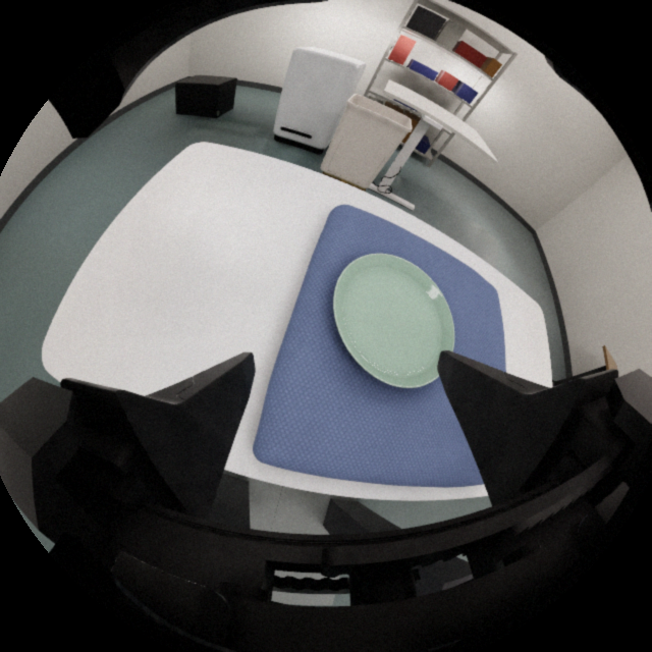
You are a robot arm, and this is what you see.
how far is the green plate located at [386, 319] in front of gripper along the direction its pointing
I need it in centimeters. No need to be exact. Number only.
22
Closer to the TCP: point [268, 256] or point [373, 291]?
point [373, 291]
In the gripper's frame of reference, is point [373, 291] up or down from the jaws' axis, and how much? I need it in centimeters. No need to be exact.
2 down
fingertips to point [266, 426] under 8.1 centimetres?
No.
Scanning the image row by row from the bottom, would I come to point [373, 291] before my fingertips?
No.
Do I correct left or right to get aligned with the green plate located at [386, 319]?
right
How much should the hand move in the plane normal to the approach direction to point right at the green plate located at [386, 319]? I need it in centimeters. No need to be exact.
7 right, 6 down
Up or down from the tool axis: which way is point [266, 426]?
down
